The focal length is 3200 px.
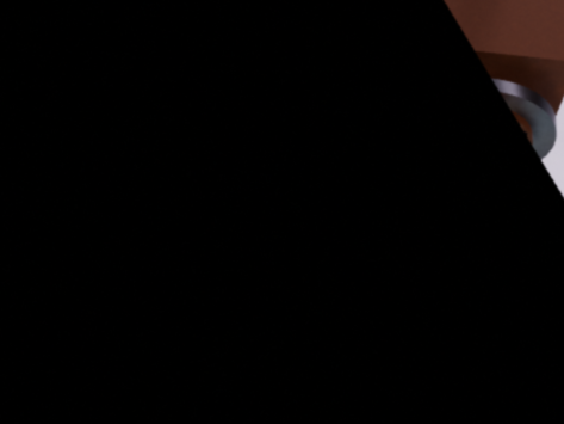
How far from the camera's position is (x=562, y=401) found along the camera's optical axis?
2.421m

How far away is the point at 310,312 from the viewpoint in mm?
2429

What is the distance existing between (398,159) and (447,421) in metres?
0.230

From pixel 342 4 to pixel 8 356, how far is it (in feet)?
1.279

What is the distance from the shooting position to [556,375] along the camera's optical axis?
243.2cm

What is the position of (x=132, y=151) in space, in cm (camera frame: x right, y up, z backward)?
(-11.6, 4.7, -248.1)

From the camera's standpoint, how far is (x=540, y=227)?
98.35 inches

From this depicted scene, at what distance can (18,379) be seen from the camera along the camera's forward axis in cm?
253.1

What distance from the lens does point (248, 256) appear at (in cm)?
244.7

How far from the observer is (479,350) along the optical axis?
7.984 feet

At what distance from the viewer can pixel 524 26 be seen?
3.255 metres

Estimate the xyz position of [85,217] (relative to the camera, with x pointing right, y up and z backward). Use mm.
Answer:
(-150, -5, -2444)

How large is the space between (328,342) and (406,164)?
6.89 inches

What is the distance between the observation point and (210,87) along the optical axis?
2.522 metres

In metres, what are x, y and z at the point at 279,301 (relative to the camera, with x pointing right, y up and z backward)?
(-0.002, -0.068, -2.430)
